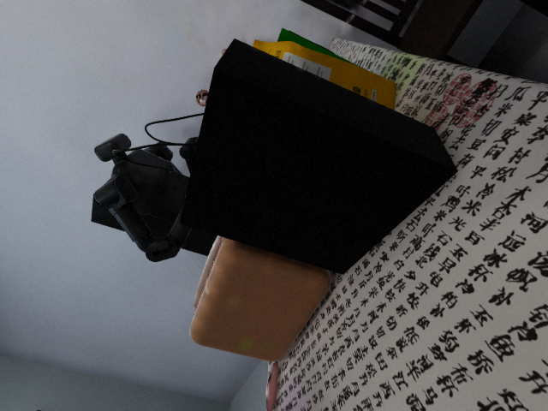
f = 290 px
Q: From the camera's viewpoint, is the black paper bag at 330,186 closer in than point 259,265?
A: yes
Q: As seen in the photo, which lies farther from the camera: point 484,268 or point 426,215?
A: point 426,215
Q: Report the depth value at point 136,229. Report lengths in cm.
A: 118.7
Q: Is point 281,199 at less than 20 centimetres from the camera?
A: no
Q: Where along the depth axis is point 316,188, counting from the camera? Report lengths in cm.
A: 39.6
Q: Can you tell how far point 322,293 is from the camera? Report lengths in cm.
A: 55.6
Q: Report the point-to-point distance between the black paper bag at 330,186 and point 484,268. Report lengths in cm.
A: 19.1
